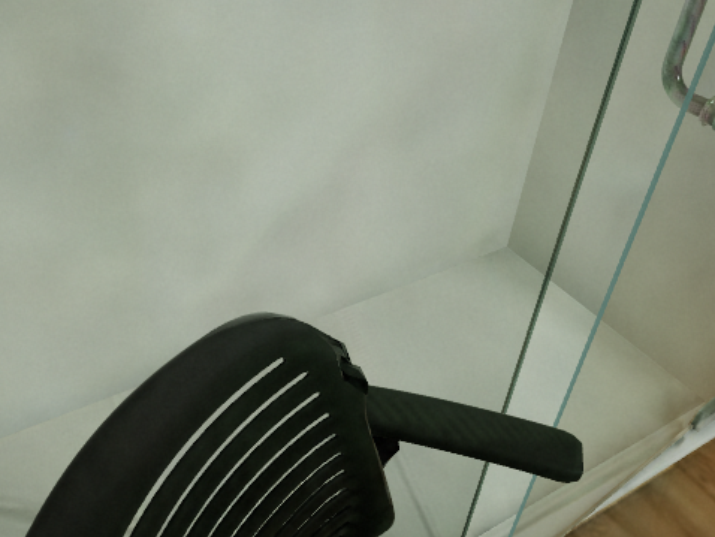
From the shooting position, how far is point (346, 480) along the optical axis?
65.6 centimetres

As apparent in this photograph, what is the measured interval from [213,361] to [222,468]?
0.269ft

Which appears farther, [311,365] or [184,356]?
[311,365]

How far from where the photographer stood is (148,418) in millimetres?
445

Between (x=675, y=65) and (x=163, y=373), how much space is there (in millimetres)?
587

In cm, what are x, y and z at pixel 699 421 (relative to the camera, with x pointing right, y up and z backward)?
(74.1, -33.4, -160.4)

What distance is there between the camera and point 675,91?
74.7cm

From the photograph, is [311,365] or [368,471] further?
[368,471]

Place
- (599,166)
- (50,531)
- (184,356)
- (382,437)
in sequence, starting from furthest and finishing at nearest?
(599,166) → (382,437) → (184,356) → (50,531)

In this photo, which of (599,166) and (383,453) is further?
(599,166)

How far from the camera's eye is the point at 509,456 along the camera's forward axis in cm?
65.5

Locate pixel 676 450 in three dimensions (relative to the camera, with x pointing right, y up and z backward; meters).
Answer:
(0.681, -0.392, -1.573)

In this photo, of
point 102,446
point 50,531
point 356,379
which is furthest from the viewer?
point 356,379

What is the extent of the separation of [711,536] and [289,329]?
1260 mm

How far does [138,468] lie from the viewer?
1.409 ft

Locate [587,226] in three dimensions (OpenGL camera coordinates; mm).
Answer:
(576, 104, -1847)

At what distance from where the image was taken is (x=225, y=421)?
50.3 cm

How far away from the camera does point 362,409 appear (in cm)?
61.5

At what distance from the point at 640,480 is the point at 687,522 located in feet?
0.360

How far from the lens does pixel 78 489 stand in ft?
1.297

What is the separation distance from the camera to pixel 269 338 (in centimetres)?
52.5

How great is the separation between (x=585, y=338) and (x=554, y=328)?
0.079 metres

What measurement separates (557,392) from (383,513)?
1.078 meters
